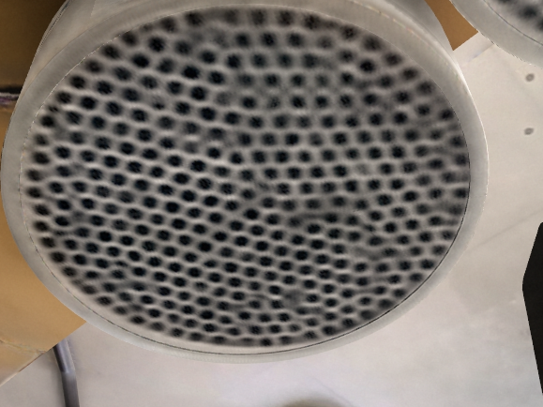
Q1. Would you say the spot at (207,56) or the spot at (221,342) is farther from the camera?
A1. The spot at (221,342)

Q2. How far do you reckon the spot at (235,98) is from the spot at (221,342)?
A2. About 2.3 inches

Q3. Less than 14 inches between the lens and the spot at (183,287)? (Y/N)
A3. Y

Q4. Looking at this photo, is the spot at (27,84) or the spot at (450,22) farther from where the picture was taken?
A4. The spot at (450,22)

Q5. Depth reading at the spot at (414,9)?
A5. About 5.1 inches

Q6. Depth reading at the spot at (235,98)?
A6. About 5.0 inches

